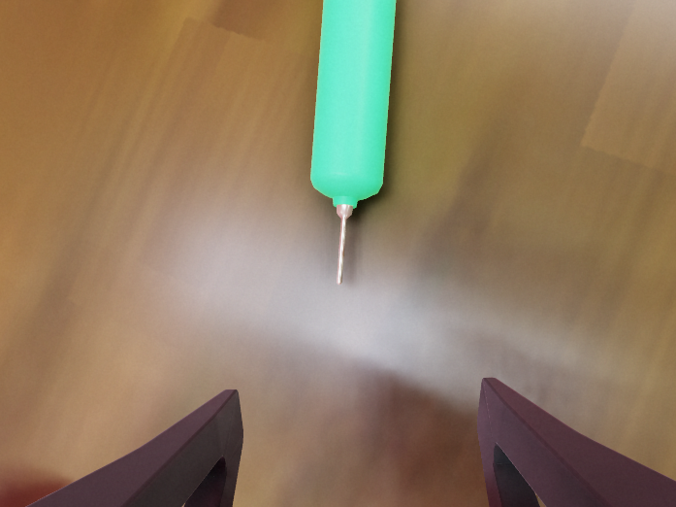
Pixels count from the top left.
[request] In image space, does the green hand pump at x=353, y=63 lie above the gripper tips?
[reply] yes
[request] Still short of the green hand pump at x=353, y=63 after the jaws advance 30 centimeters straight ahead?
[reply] no
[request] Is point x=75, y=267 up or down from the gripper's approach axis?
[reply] down
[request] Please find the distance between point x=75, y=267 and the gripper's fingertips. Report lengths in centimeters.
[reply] ~18.0 centimeters
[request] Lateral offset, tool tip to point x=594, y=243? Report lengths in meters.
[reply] 0.091 meters right
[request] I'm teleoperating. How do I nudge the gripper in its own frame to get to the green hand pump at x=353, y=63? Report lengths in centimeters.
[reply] 0.3 centimeters left, 6.4 centimeters up, 11.7 centimeters forward
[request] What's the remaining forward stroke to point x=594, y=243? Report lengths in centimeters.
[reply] ~9.8 centimeters
